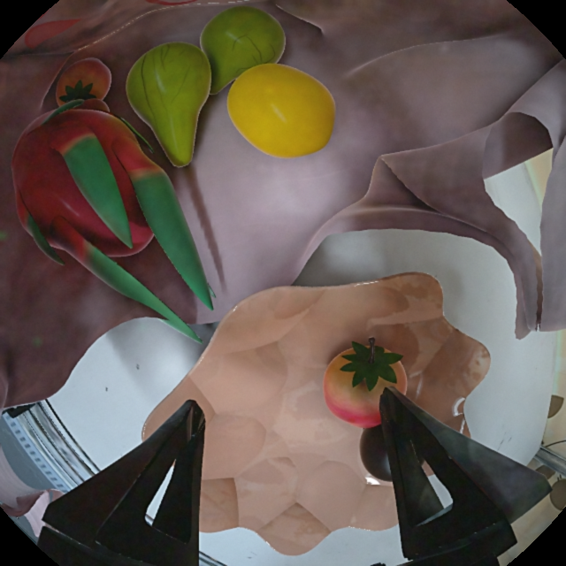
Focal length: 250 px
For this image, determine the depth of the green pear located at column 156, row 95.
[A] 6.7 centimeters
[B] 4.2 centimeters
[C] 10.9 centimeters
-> [C] 10.9 centimeters
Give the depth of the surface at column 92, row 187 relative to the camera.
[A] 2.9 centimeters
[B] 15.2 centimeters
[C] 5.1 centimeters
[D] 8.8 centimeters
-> [D] 8.8 centimeters
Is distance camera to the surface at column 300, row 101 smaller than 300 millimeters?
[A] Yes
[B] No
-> [A] Yes
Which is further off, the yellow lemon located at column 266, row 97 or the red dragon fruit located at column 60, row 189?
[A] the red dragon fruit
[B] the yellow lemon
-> [B] the yellow lemon
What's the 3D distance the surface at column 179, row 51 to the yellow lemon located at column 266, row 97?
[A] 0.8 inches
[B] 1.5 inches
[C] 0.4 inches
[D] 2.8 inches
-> [D] 2.8 inches
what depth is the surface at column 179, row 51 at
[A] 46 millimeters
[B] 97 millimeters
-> [B] 97 millimeters
